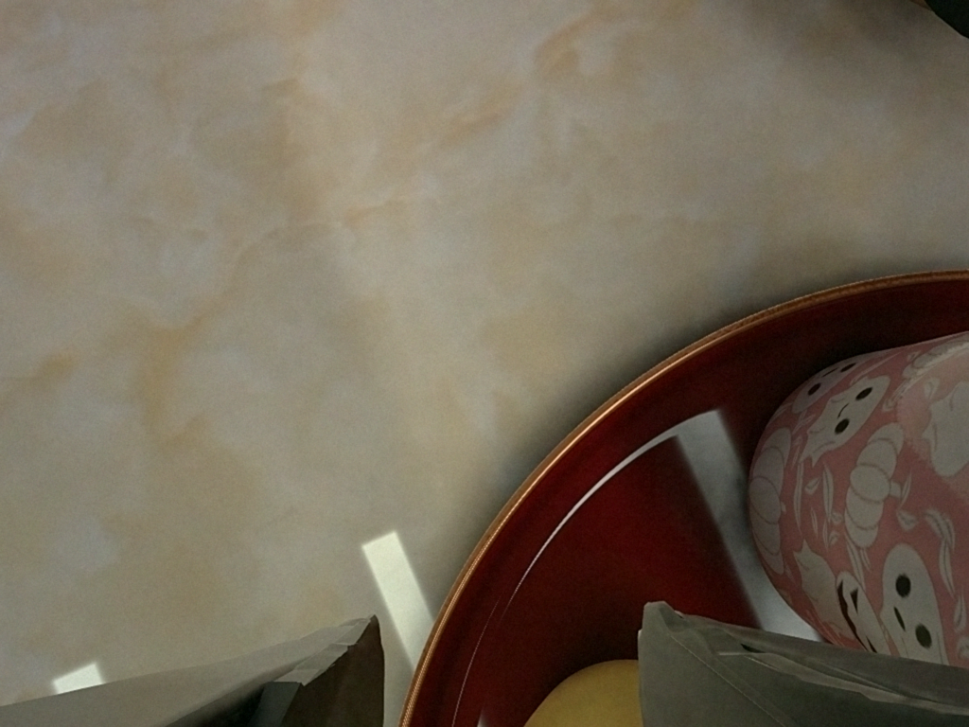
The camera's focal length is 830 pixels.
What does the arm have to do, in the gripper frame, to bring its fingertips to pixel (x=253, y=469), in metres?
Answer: left: 0.070 metres; down: 0.078 metres; forward: 0.125 metres
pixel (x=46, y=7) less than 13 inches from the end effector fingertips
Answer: yes
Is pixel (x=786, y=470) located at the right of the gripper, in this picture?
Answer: yes
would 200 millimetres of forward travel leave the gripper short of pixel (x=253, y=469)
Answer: no
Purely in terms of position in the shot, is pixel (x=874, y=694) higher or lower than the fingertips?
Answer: lower
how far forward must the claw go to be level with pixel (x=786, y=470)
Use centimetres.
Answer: 9.3 centimetres
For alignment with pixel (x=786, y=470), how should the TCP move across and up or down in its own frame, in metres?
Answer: right: 0.070 metres; down: 0.054 metres
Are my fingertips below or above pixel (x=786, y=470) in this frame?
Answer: below
